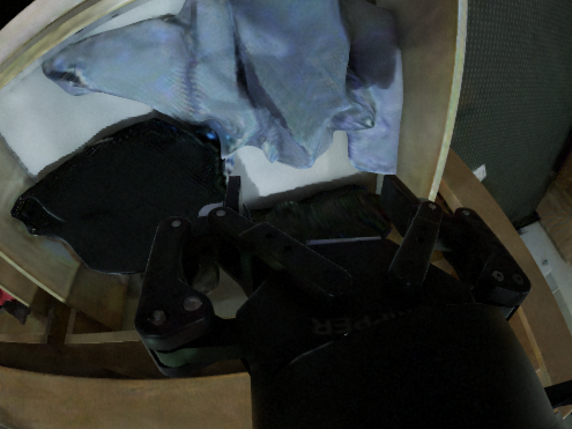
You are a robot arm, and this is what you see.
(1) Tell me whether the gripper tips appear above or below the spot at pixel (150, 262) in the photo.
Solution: The gripper tips appear above the spot at pixel (150, 262) in the photo.
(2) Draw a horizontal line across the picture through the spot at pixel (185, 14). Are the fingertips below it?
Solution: Yes.
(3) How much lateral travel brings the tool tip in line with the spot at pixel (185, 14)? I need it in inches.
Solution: Best guess: 4.0 in left.
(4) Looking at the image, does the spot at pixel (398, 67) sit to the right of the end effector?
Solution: yes
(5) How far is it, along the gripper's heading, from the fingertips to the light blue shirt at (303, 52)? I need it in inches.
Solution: Approx. 4.6 in.
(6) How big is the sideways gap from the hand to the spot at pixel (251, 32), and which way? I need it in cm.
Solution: Just about 3.7 cm left.
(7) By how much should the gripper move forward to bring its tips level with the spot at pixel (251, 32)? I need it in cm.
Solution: Around 11.5 cm forward.
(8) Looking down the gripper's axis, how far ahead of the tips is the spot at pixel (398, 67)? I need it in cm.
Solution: 15.4 cm along the approach axis.
